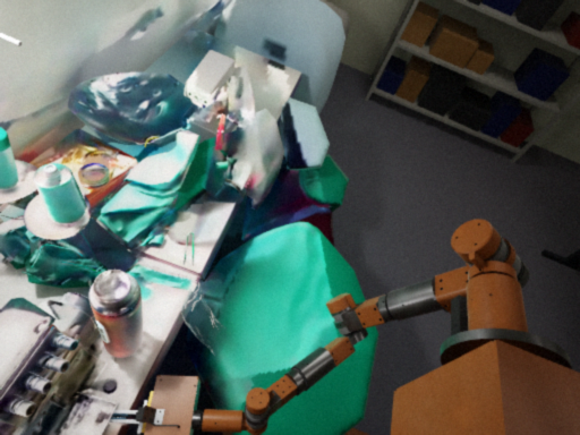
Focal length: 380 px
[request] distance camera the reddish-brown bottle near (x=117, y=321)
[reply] ~679 millimeters
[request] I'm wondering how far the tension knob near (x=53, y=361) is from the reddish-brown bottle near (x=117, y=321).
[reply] ~111 millimeters
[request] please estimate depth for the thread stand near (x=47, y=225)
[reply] ~708 millimeters
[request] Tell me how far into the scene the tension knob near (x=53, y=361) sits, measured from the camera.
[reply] ~628 millimeters
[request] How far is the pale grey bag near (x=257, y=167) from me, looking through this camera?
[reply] ~1315 millimeters
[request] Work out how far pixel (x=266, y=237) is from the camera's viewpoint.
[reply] ~1379 millimeters
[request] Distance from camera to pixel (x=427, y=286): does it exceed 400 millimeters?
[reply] yes
